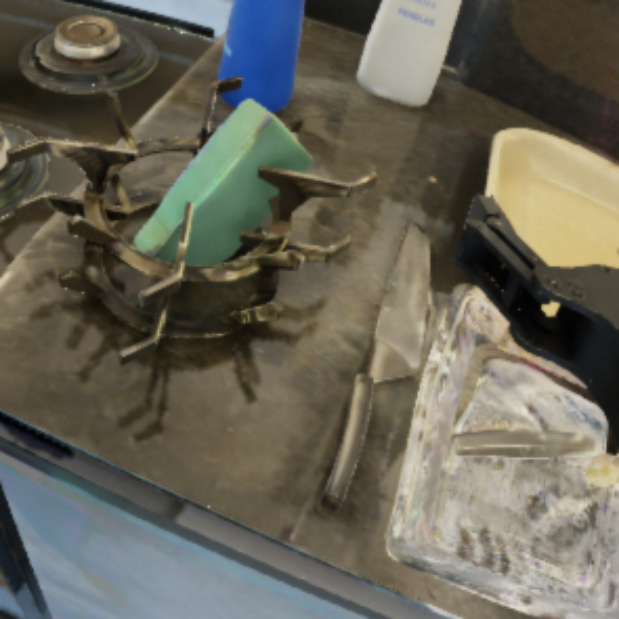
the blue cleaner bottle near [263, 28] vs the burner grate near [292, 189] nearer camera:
The burner grate
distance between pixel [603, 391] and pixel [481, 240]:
0.07 meters
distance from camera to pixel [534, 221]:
0.57 meters
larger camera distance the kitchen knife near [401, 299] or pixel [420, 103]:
Pixel [420, 103]
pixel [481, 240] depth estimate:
0.25 meters
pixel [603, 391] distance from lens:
0.21 meters
